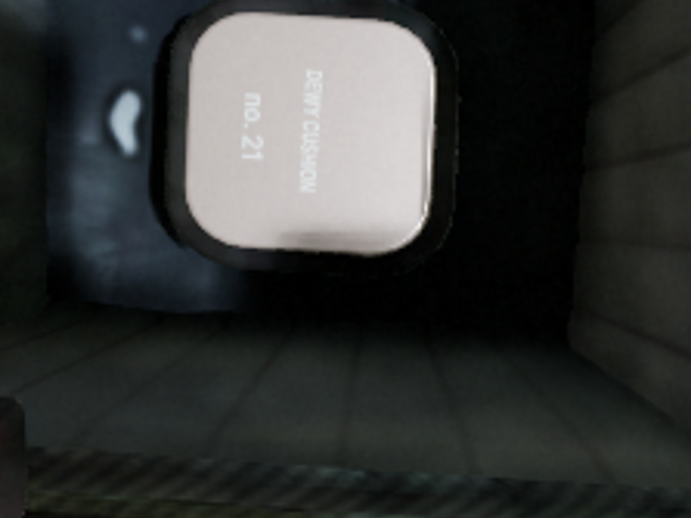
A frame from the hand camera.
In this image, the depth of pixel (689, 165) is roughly 185 mm.
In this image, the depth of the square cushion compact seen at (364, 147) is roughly 261 mm.
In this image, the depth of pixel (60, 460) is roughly 138 mm.
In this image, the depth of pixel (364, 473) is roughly 138 mm.
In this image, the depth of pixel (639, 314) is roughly 211 mm.
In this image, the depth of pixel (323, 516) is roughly 138 mm.
